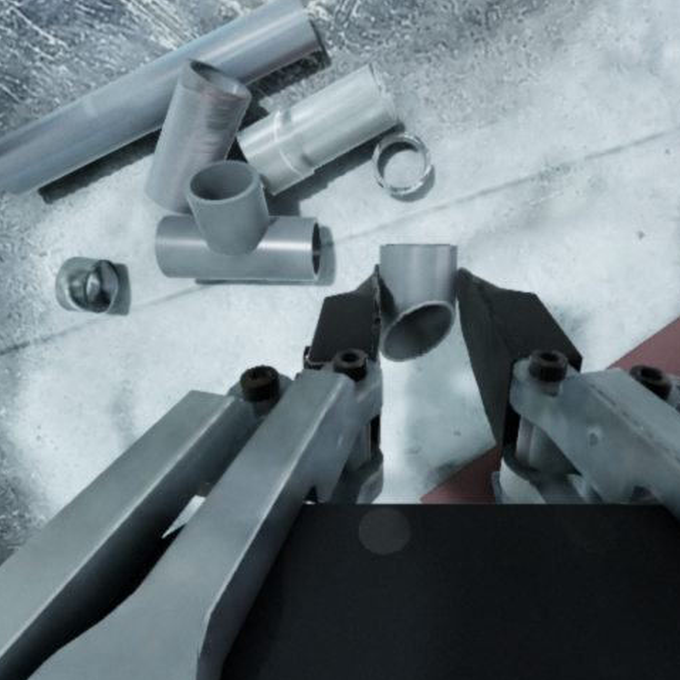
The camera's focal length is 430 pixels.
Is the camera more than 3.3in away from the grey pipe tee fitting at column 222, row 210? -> Yes.
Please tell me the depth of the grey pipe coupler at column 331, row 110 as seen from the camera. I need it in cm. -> ~15.6cm.
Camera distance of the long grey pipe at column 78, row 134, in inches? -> ~6.8in.
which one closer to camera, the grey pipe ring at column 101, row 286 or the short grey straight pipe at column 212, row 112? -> The short grey straight pipe.
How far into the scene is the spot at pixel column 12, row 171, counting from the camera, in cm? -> ~18.1cm.
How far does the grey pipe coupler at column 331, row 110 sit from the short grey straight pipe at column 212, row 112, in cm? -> ~4.3cm.
